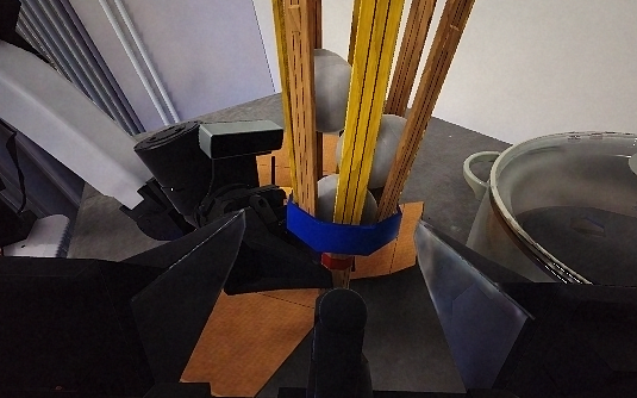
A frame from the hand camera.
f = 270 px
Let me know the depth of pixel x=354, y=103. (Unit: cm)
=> 9
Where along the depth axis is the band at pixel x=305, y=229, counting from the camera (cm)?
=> 13
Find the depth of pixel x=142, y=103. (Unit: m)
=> 1.37
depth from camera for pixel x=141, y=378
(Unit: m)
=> 0.08
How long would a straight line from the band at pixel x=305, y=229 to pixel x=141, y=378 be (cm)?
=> 8
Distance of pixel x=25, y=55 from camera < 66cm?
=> Yes
